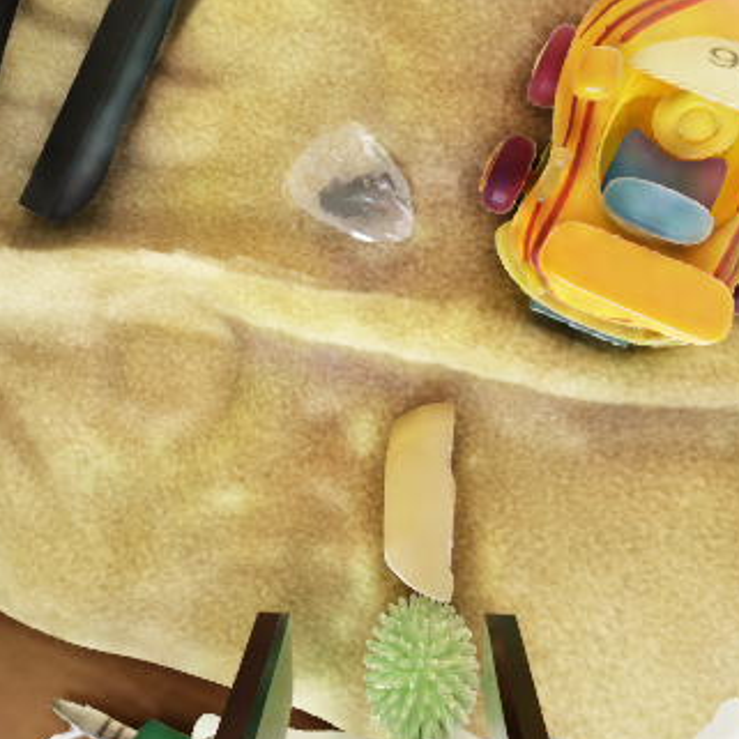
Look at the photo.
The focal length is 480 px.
1. If I'm looking through this camera, how far away is point <689, 125> in centimeters? No need to be exact.
11
2. If I'm looking through this camera, how far away is the curved tan strip @ <420, 546> in centimeters? No need to be exact.
18
3. If I'm looking through this camera, how far away is point <203, 189> in centimeters? No need to be exact.
20
4. If I'm looking through this camera, how far away is point <100, 636> in centimeters? No need to be exact.
24
5. If I'm looking through this camera, how far away is point <397, 710> in centimeters? No need to be exact.
18
6. If I'm looking through this camera, how far away is point <521, 602> in centimeters? No need to be exact.
20
7. Okay, point <572, 215> versus point <189, 696>: which one's closer to the camera?
point <572, 215>
8. How far apart are the curved tan strip @ <420, 546> and point <189, 696> in real space, point to point in centimeters? No need to be exact.
13
